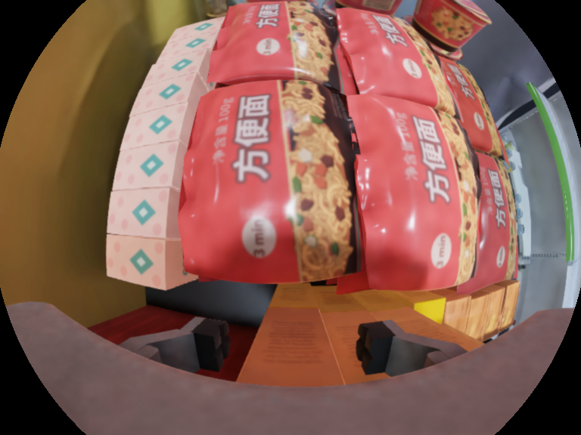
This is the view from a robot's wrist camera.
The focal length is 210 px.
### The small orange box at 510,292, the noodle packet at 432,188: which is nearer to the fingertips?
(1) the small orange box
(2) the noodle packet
2

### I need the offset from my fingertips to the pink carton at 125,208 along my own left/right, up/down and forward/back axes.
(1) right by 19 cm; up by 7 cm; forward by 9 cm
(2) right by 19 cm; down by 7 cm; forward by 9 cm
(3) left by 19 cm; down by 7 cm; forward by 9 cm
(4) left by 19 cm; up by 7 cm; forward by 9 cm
4

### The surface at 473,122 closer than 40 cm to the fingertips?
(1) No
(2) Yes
2

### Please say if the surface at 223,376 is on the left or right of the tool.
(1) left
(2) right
1

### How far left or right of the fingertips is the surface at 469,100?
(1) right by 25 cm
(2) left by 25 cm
1

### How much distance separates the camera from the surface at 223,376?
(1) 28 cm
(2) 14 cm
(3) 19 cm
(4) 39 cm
2

